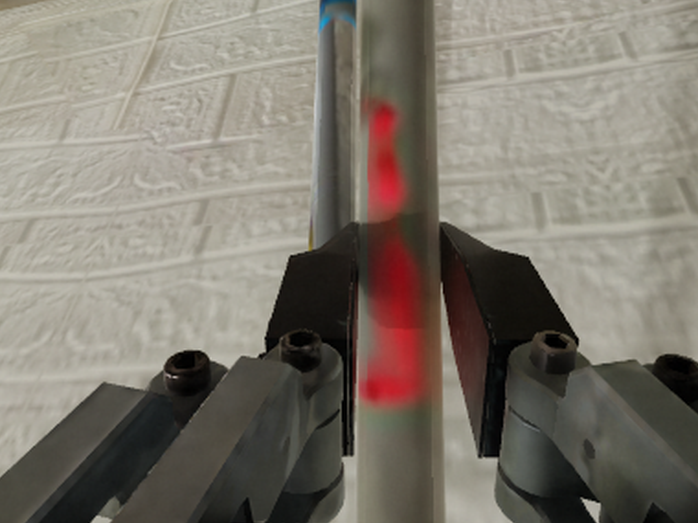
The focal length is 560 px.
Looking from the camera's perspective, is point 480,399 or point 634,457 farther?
point 480,399

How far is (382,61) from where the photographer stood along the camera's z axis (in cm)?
12.6

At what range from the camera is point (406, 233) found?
4.73 inches

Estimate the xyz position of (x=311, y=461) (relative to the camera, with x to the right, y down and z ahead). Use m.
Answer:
(-0.004, 0.024, 0.071)

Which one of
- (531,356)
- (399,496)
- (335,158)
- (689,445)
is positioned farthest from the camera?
(335,158)

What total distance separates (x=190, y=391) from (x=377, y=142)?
7.7cm

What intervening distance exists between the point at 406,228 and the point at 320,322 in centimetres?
4.6

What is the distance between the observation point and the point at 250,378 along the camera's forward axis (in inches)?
2.20

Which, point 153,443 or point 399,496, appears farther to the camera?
point 399,496

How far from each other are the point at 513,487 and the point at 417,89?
8.5 centimetres

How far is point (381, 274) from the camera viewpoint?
12.0cm

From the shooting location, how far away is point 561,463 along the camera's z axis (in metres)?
0.07

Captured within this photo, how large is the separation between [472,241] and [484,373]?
37 mm

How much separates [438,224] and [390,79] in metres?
0.04

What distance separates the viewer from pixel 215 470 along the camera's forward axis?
46 mm

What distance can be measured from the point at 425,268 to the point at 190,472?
0.268 feet

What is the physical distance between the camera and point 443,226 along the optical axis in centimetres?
12.4

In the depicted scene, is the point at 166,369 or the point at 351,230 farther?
the point at 351,230

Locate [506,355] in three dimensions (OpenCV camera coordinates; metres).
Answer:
(0.021, 0.012, 0.077)

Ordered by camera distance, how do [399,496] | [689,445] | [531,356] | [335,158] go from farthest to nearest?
1. [335,158]
2. [399,496]
3. [531,356]
4. [689,445]

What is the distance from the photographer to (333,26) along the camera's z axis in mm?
314

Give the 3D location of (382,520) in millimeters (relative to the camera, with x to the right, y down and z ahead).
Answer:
(7, 50, 114)

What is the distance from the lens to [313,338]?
69 mm
